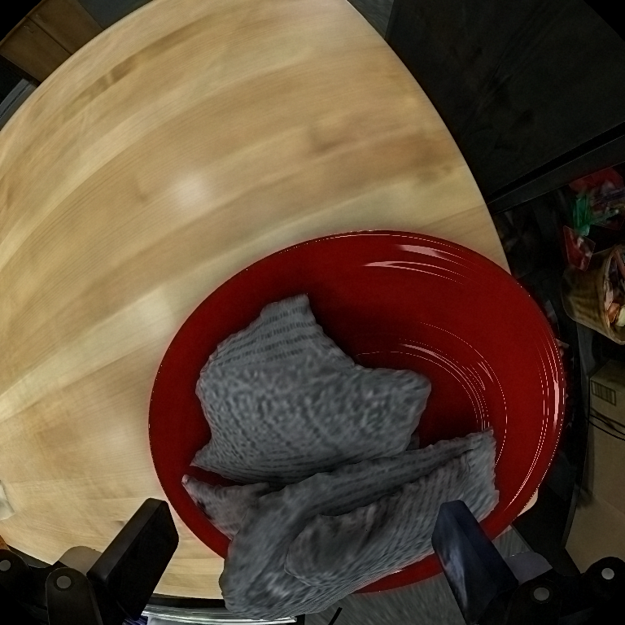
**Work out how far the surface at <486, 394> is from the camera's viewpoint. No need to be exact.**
Approx. 15 cm

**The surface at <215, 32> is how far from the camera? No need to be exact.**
Approx. 13 cm

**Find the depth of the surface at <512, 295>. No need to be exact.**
Approx. 12 cm

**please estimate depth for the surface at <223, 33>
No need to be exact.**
Approx. 13 cm

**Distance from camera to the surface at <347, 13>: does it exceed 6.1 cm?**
Yes

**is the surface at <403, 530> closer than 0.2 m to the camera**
Yes

